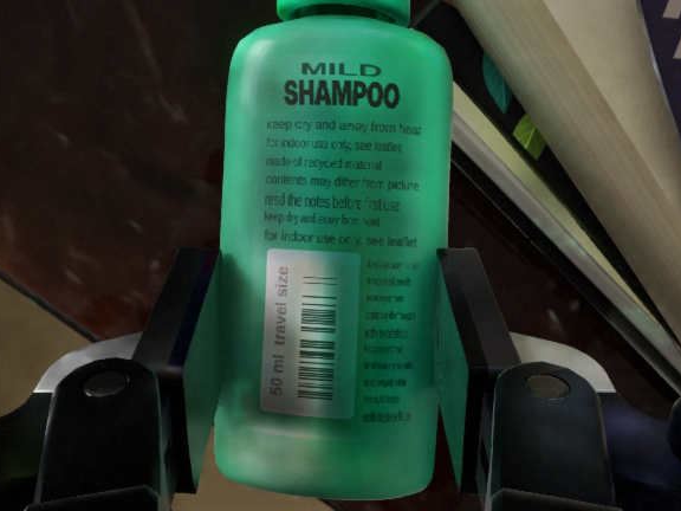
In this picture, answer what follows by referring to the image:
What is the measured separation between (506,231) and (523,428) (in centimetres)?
13.0

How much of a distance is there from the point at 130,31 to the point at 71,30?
1.6cm

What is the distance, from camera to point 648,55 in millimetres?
108

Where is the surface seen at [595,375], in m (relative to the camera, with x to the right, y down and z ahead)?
(0.034, 0.016, 0.096)

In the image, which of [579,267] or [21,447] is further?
[579,267]

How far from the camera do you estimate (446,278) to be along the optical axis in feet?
0.373

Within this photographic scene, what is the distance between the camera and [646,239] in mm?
134

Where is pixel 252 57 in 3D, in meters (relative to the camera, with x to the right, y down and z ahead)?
(-0.015, -0.033, 0.121)

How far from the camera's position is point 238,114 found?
12.2 centimetres

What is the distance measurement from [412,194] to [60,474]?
71 mm

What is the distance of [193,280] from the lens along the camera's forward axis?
11.2cm

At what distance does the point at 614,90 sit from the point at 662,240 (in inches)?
1.34

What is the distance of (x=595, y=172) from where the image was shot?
131 mm

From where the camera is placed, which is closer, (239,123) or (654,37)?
(654,37)

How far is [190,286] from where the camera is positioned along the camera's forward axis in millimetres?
111

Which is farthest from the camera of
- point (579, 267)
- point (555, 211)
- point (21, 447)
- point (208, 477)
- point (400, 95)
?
point (208, 477)

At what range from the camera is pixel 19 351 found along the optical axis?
490mm
